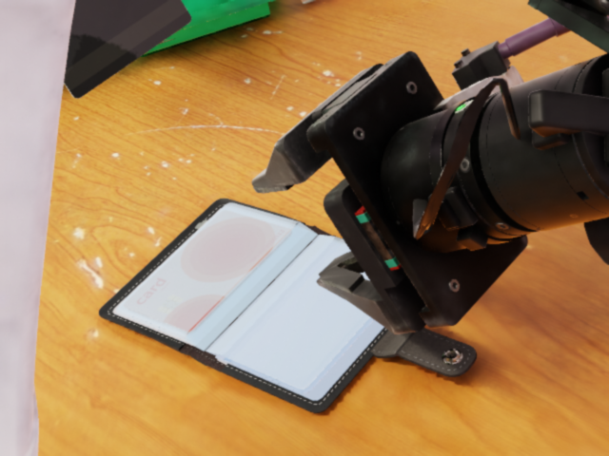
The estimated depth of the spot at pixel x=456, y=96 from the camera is 53.1 centimetres.
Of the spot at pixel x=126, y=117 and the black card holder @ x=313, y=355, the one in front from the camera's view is the black card holder @ x=313, y=355.
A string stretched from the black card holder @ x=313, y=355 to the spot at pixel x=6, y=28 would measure 32.0 centimetres.
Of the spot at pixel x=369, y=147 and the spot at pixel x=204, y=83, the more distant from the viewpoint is the spot at pixel x=204, y=83.
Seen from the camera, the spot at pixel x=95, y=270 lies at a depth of 71.0 centimetres.
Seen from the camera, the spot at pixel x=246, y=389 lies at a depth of 60.9 centimetres.
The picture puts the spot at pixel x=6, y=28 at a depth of 31.2 centimetres.
